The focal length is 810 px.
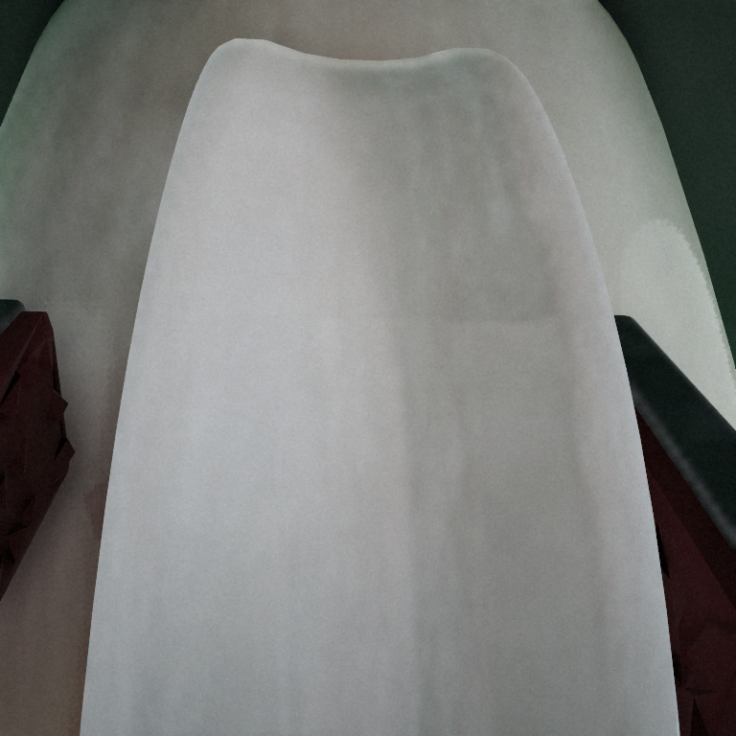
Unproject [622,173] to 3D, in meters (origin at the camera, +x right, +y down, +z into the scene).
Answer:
(0.037, -0.028, 0.119)

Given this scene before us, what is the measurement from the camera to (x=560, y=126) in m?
0.12

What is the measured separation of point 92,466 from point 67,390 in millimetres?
11

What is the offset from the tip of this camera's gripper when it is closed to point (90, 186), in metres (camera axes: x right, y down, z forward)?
(-0.031, -0.027, 0.030)

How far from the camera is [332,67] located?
0.06 m

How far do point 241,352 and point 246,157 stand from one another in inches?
0.56

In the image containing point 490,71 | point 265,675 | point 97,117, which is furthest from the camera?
point 97,117

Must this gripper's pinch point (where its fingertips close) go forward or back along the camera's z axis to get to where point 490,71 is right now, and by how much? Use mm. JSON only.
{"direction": "back", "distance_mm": 19}

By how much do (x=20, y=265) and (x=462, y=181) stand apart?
0.253ft

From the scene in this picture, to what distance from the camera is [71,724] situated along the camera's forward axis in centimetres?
7.4

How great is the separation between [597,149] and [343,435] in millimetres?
93

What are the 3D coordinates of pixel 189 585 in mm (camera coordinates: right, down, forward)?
(-7, 9, 32)

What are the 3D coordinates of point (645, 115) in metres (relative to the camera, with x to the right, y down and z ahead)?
(0.048, -0.044, 0.141)

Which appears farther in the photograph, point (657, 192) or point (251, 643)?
point (657, 192)

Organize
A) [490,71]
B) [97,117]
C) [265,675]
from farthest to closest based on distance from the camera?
[97,117]
[490,71]
[265,675]

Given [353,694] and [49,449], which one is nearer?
[353,694]

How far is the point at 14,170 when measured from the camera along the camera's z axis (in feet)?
0.40

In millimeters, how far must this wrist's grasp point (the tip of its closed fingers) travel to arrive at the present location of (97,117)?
63

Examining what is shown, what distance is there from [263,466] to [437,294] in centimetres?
1.3

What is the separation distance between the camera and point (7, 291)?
0.343 ft

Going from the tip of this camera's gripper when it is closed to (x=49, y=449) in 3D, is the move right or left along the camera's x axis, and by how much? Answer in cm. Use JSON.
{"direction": "left", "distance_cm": 2.3}

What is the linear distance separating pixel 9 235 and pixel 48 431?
0.05 meters

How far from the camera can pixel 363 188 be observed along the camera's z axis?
4.8cm

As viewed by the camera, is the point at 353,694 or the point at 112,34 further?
the point at 112,34

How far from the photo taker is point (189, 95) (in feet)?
0.36

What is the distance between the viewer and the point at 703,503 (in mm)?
49

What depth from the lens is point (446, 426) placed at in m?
0.04
